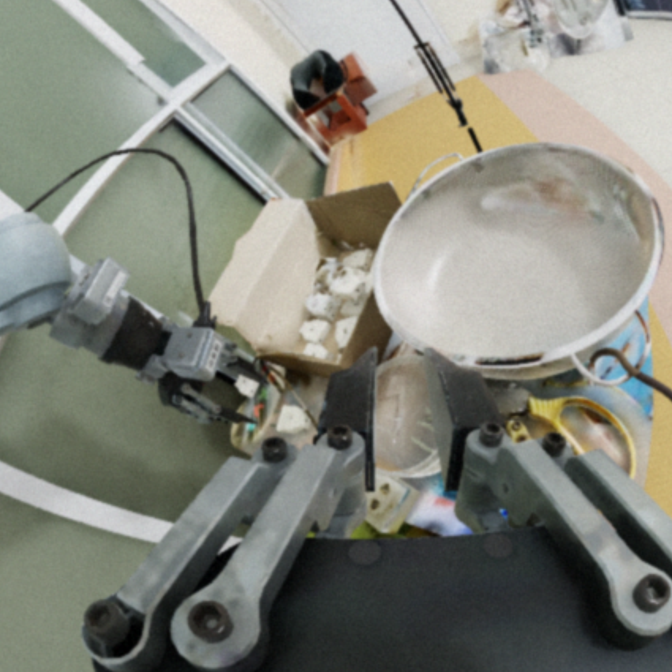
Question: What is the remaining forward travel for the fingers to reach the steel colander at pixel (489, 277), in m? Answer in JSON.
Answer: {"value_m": 0.272}

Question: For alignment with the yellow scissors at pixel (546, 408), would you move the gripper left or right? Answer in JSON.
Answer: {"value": "right"}

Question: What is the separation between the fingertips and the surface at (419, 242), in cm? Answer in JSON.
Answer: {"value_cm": 32.3}

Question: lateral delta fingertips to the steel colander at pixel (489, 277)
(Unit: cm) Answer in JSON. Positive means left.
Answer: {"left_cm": -11.7}

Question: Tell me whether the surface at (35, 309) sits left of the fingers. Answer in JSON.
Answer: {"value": true}

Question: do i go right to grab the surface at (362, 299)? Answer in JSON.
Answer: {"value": false}

